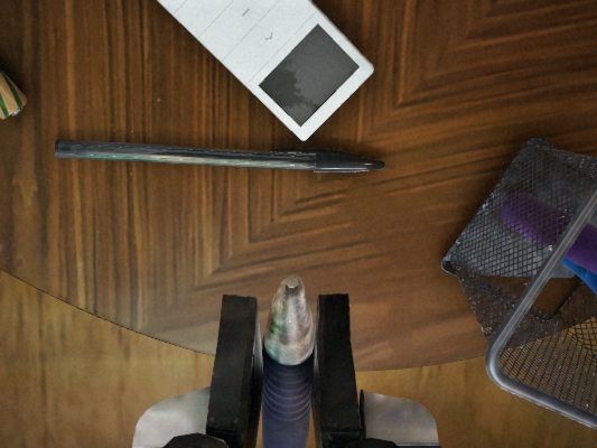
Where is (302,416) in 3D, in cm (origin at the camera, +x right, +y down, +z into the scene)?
(0.1, 4.1, 16.3)

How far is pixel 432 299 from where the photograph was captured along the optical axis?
38.5cm

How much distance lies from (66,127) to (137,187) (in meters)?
0.04

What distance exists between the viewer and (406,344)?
39.1 cm

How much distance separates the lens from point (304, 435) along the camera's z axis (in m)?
0.17

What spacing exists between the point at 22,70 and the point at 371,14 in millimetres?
153

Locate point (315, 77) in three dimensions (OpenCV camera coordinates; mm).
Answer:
(7, -63, 329)

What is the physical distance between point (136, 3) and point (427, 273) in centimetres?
18.6

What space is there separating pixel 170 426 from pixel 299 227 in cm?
24.4

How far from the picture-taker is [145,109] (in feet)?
1.11

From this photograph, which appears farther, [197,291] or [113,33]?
[197,291]

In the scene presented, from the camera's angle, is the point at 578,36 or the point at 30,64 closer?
the point at 30,64

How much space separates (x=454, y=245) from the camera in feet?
1.23

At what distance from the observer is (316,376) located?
13.8 centimetres

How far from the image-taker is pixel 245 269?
36.8cm

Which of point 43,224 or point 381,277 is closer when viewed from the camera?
point 43,224

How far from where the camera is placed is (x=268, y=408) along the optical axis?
0.16m
